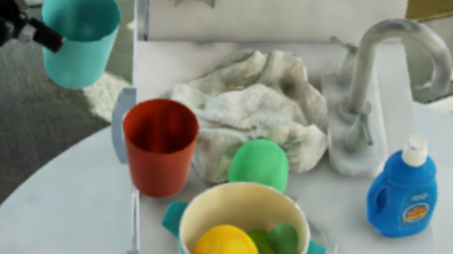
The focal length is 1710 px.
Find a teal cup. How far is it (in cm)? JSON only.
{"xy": [79, 16], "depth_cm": 167.7}
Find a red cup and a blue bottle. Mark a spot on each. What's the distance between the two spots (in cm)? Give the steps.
Red cup: pixel (148, 143), depth ≈ 177.1 cm
Blue bottle: pixel (396, 207), depth ≈ 171.0 cm
Gap in the image plane ≈ 26.1 cm
Depth gap = 177.1 − 171.0 = 6.1 cm
Distance = √(gap in the image plane² + depth gap²) = √(26.1² + 6.1²) = 26.8 cm
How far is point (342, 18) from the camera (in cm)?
190.7
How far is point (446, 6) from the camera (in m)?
3.503
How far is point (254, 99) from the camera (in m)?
1.811
